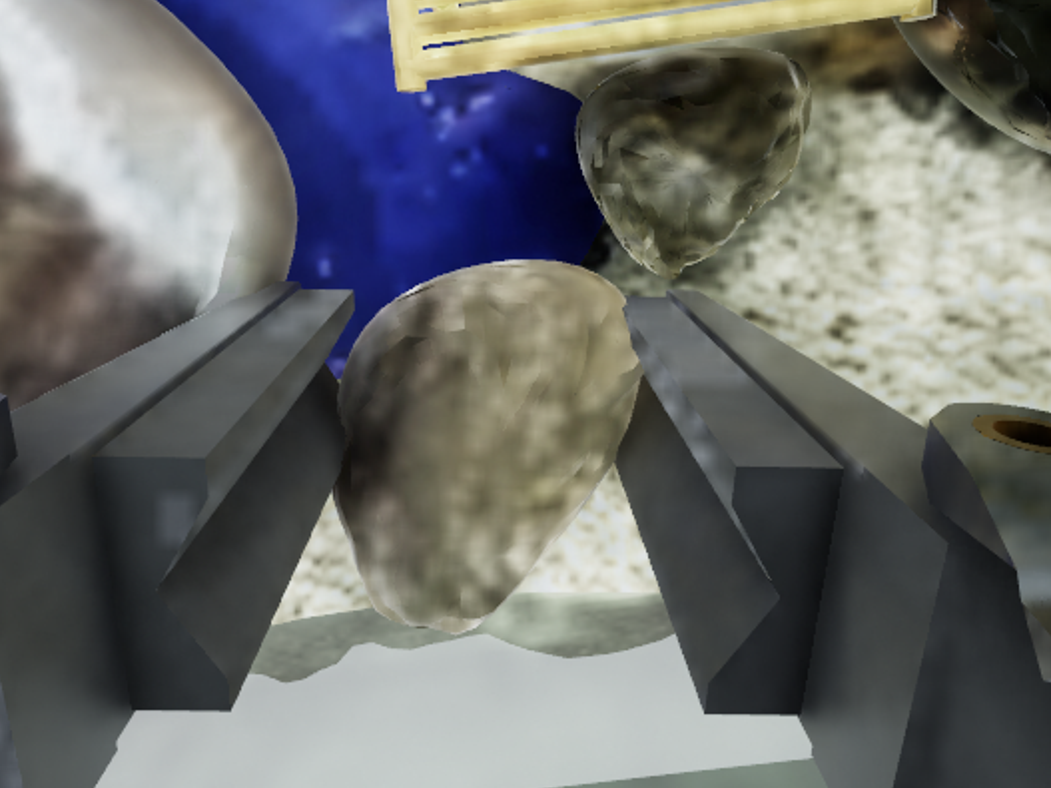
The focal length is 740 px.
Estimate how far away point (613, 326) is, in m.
0.094
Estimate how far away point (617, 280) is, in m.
0.130
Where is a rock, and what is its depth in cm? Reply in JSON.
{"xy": [491, 421], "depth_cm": 9.3}
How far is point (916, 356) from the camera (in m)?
0.117
